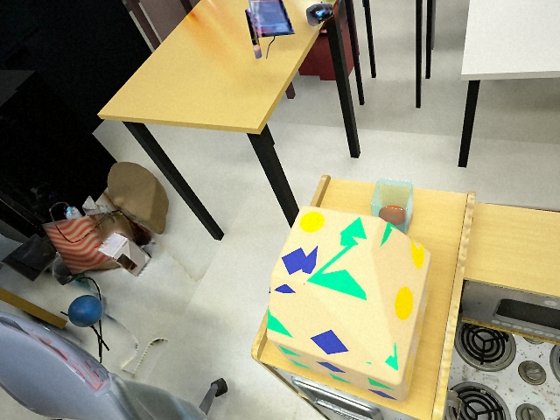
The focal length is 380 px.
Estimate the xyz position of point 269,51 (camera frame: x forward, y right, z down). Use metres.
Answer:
(1.309, -0.038, -0.551)

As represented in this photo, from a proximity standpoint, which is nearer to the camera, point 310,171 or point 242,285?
point 242,285

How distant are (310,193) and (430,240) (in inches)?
57.64

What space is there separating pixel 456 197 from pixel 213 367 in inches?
53.86

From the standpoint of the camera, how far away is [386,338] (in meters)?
0.435

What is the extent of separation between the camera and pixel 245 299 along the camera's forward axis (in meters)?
1.819

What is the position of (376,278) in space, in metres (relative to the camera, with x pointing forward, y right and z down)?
(0.453, 0.116, 0.082)

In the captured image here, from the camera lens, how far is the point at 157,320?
74.29 inches

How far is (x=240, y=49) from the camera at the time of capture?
4.501 ft

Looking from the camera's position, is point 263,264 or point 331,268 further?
point 263,264

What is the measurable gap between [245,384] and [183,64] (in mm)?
1312

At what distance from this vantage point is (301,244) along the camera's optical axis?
1.621ft

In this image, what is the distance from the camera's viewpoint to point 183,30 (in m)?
1.605

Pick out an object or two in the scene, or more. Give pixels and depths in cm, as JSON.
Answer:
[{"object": "multicolored block", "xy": [375, 278], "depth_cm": 45.2}]

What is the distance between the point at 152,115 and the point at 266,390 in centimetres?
115.8

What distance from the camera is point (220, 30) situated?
150.8 centimetres

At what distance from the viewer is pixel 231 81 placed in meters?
1.260

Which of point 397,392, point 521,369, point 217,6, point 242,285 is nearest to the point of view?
point 397,392
